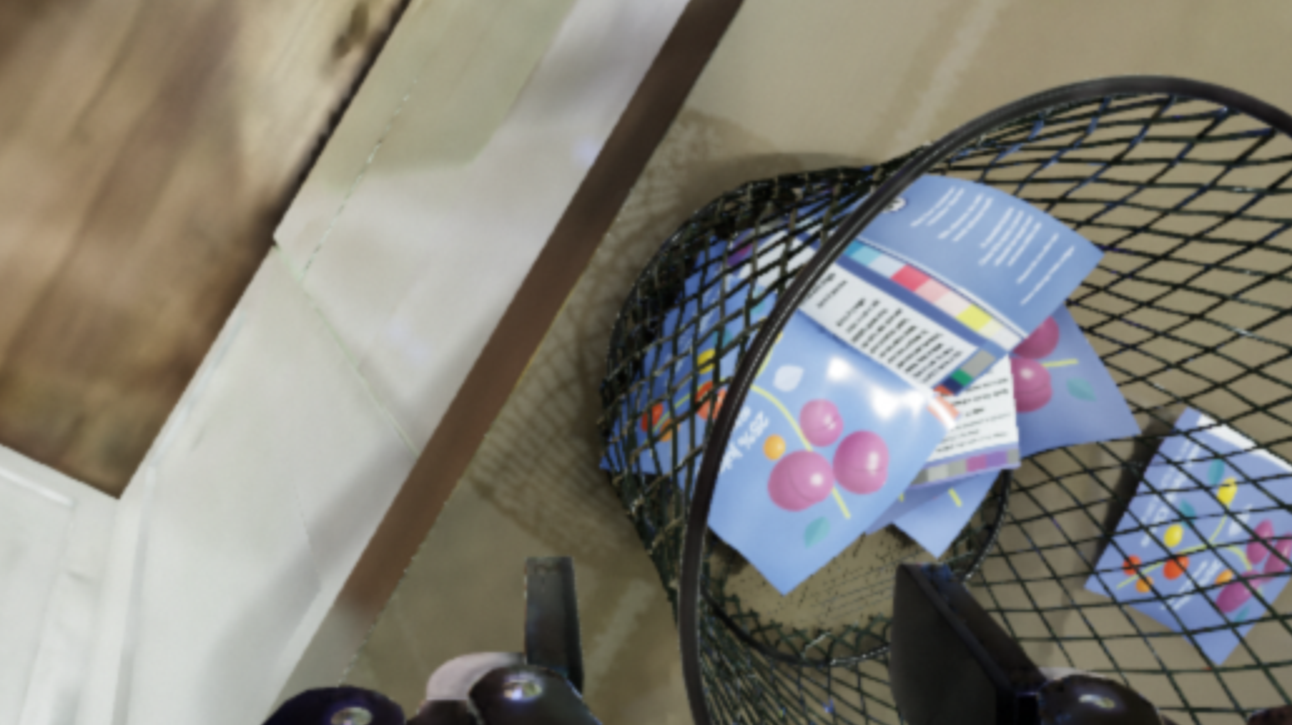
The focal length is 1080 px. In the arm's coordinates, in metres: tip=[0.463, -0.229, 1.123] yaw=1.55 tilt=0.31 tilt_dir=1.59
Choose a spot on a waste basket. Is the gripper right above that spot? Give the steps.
Waste basket: at (693, 663)
Where the gripper would land: (264, 200)
Error right in the picture ≈ 0.002 m
Error up in the picture ≈ -0.017 m
Picture right, in the arm's axes = (cos(yaw), sin(yaw)) = (cos(1.55), sin(1.55)) = (0.021, 1.000)
Picture up, in the arm's axes = (-sin(yaw), cos(yaw)) = (-1.000, 0.021)
Move = error right × picture right + error up × picture up = 0.002 × (0.021, 1.000) + (-0.017) × (-1.000, 0.021) = (0.017, 0.002) m
New position = tip + move = (0.463, -0.229) + (0.017, 0.002) = (0.480, -0.227) m
Distance to move = √(0.017² + 0.002²) = 0.017 m
Lined up (within 0.02 m)? 0.017 < 0.02, so yes
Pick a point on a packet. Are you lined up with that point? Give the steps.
Packet: at (997, 442)
Where the gripper would land: (264, 200)
Error right in the picture ≈ 0.127 m
Error up in the picture ≈ -0.010 m
Picture right, in the arm's axes = (cos(yaw), sin(yaw)) = (cos(1.55), sin(1.55)) = (0.021, 1.000)
Picture up, in the arm's axes = (-sin(yaw), cos(yaw)) = (-1.000, 0.021)
Move = error right × picture right + error up × picture up = 0.127 × (0.021, 1.000) + (-0.010) × (-1.000, 0.021) = (0.013, 0.127) m
New position = tip + move = (0.463, -0.229) + (0.013, 0.127) = (0.476, -0.102) m
Distance to move = √(0.013² + 0.127²) = 0.128 m
Lined up (within 0.02 m)? 0.128 ≥ 0.02, so no
